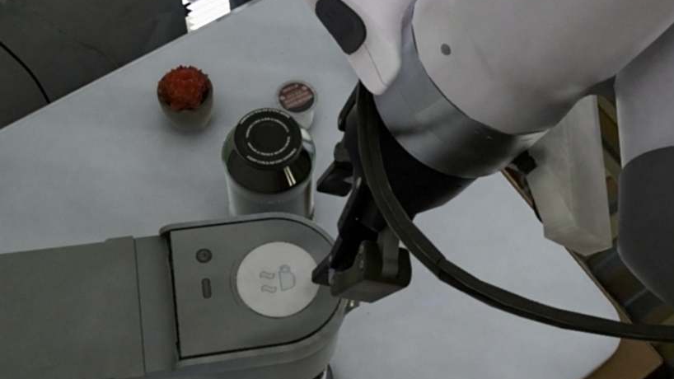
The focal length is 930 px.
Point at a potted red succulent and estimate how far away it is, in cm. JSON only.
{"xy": [194, 95], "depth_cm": 102.2}
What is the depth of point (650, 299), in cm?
112.0
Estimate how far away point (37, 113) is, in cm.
109.3
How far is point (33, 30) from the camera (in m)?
1.517
